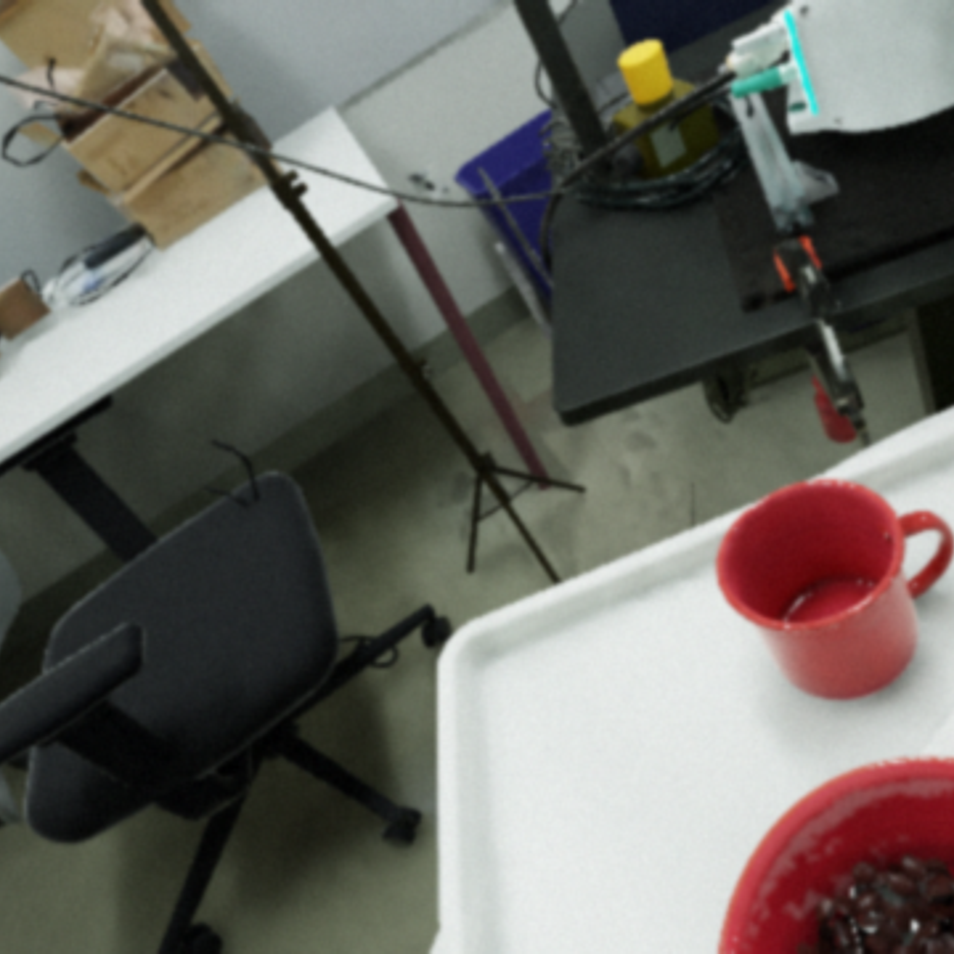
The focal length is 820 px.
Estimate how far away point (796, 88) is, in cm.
67.2
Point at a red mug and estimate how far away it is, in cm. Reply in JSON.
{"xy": [804, 549], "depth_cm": 45.4}
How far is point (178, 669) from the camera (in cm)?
114.6
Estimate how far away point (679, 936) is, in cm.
37.9
